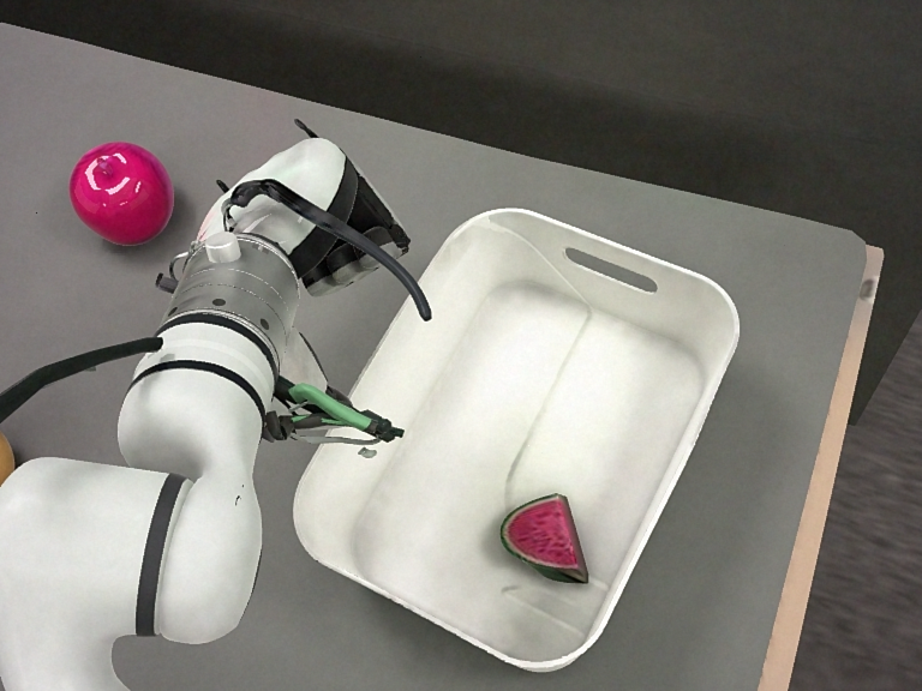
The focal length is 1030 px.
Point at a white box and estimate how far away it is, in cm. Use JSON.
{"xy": [509, 307], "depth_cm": 79.9}
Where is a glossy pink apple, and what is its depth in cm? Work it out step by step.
Pixel: (99, 194)
Edges: (84, 154), (161, 231)
Apparent span = √((161 - 84)² + (231 - 154)²) = 109 px
Actual span ≈ 8.5 cm
Distance from the camera = focal length × actual span / apparent span = 1030 × 8.5 / 109 = 80.3 cm
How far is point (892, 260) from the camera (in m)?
1.136
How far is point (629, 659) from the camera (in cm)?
67.5
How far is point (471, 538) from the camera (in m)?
0.723
